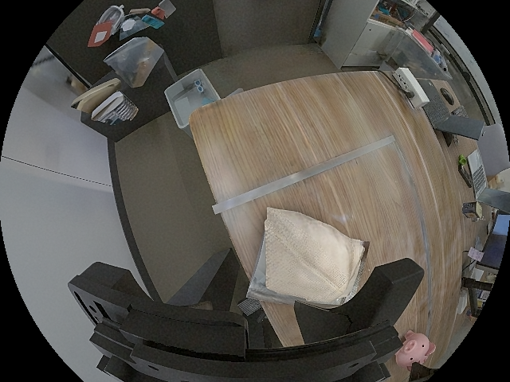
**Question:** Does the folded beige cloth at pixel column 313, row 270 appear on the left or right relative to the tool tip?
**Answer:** Right

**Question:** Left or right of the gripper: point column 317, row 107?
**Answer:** Right

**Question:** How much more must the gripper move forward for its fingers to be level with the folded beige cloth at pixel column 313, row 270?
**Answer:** Approx. 4.4 in

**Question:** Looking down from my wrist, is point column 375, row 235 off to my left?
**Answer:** No

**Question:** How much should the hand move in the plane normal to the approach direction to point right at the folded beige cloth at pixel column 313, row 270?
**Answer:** Right 3.9 in and down 2.2 in

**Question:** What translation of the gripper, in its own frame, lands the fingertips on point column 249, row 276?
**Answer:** Left 0.2 in, down 3.6 in and forward 5.9 in

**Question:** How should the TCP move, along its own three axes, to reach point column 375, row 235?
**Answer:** Right 10.4 in, down 1.4 in and forward 6.7 in

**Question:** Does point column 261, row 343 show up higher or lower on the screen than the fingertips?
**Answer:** Lower

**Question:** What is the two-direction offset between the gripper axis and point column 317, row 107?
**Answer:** Right 5.7 in and up 9.1 in

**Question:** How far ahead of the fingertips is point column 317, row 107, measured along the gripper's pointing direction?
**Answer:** Approx. 10.6 in

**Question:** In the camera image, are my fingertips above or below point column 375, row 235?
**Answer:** Below

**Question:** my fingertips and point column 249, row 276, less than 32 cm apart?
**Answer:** Yes

